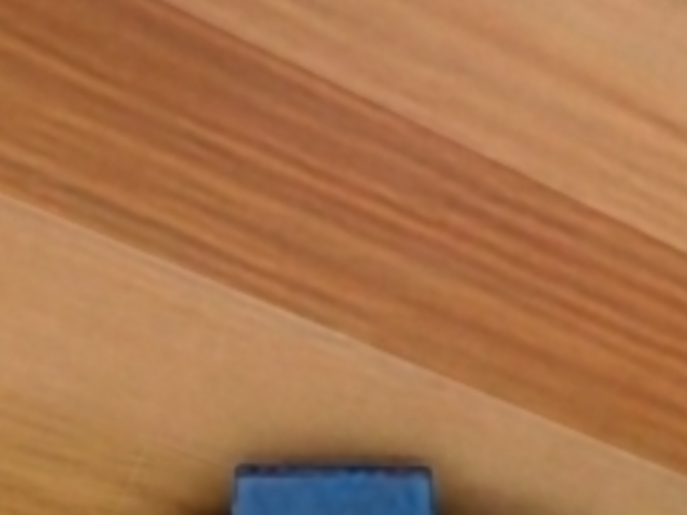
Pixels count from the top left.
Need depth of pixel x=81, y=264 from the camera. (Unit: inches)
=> Approximately 2.9 in.
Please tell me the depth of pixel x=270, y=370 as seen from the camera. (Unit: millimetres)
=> Depth: 83 mm.
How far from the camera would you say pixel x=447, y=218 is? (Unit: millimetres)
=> I'd estimate 75 mm.
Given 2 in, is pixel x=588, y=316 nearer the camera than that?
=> No.
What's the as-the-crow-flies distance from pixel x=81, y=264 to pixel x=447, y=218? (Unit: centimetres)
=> Just about 4.9 cm.
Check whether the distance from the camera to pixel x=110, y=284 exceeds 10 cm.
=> No.
